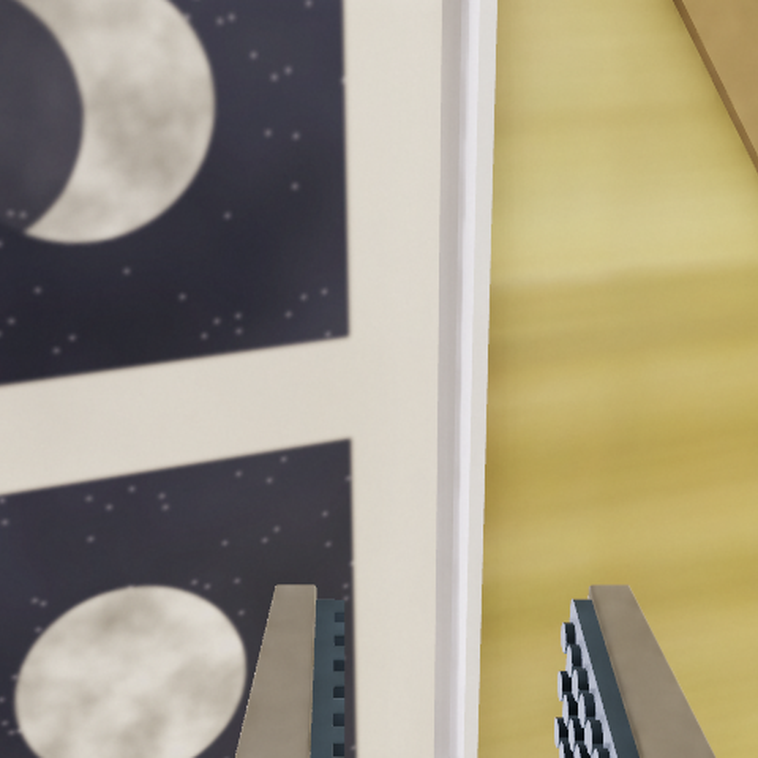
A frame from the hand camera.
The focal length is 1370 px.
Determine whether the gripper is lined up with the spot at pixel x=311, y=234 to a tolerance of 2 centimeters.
No
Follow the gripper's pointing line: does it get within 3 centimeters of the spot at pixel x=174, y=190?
No
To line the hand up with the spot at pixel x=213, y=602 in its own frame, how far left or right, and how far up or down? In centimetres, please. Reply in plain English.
The in-plane displacement from the gripper axis to the spot at pixel x=213, y=602 amounts to 2.9 centimeters to the left and 1.1 centimeters down.
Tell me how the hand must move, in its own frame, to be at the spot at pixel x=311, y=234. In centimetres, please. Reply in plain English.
Measured from the fingertips in the tool frame, the spot at pixel x=311, y=234 lies 1.5 centimeters to the left, 3.8 centimeters up and 3.8 centimeters forward.
